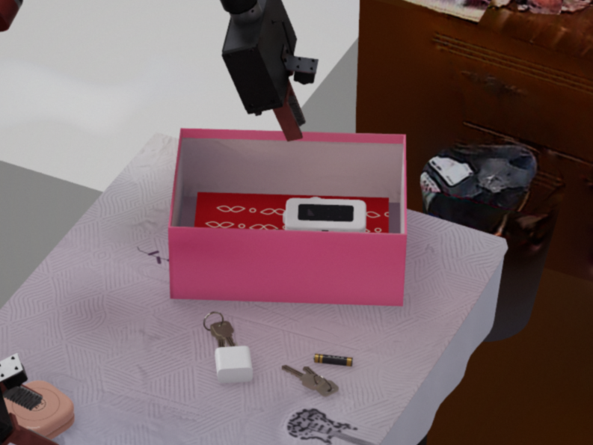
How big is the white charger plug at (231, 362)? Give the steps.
Actual size ≈ 3.9 cm
Edges: (216, 363), (251, 361)
Size in the image = sqrt((251 - 216)^2 + (363 - 361)^2) = 35 px
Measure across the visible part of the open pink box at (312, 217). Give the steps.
Actual size ≈ 29.8 cm
Edges: (169, 213), (406, 220)
Size in the image = sqrt((406 - 169)^2 + (220 - 213)^2) = 237 px
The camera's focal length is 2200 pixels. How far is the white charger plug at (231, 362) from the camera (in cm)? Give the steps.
Distance = focal length * actual size / size in the image = 2200 * 3.9 / 35 = 245.1 cm
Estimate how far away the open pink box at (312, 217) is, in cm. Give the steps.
Distance = focal length * actual size / size in the image = 2200 * 29.8 / 237 = 276.6 cm
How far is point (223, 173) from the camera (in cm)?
271.1
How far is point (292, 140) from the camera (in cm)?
267.3
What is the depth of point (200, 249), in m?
2.54
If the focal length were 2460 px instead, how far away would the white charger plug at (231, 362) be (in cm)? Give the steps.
Distance = focal length * actual size / size in the image = 2460 * 3.9 / 35 = 274.1 cm
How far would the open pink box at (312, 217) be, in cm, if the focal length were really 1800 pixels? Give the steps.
Distance = focal length * actual size / size in the image = 1800 * 29.8 / 237 = 226.3 cm
